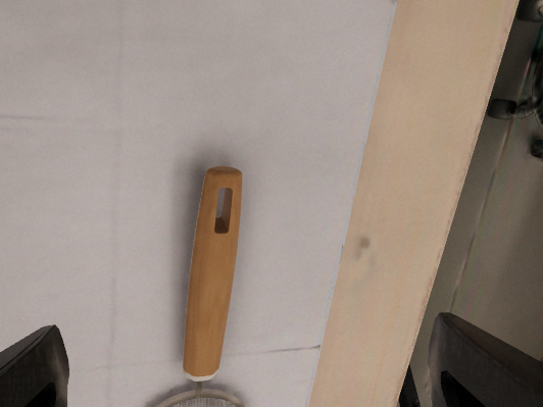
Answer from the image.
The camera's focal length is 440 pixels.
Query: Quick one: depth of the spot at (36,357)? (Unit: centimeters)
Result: 8.2 cm
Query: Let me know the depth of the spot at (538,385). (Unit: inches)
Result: 2.7 in
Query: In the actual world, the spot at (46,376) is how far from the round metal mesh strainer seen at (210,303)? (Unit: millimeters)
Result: 135 mm
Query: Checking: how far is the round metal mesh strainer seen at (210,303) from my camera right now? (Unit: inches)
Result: 8.6 in
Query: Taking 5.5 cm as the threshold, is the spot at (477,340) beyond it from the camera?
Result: yes
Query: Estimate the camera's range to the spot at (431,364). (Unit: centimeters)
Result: 10.1 cm
